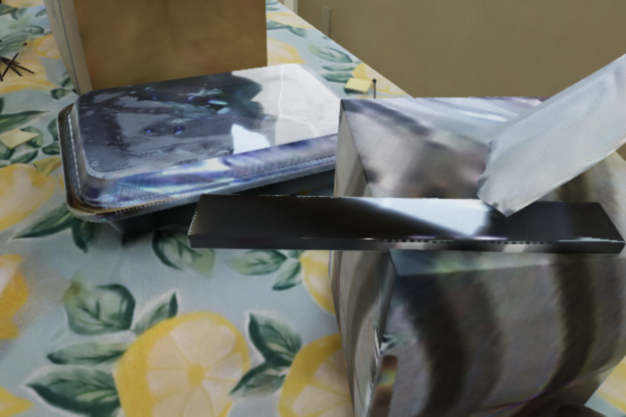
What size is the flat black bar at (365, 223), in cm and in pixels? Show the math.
Physical size ≈ 14.4 cm
Endpoints: (192, 221), (616, 227)
Size in pixels = √((616 − 192)² + (227 − 221)²) = 424 px
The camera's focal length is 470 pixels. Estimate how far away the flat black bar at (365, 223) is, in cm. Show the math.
Distance from the camera = focal length × physical size / size in pixels = 470 × 14.4 / 424 = 16.0 cm
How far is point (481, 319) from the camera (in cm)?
17.2
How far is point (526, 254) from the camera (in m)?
0.159
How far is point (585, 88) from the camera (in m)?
0.180
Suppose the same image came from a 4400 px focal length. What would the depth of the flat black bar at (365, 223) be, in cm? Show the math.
Distance from the camera = focal length × physical size / size in pixels = 4400 × 14.4 / 424 = 149.4 cm
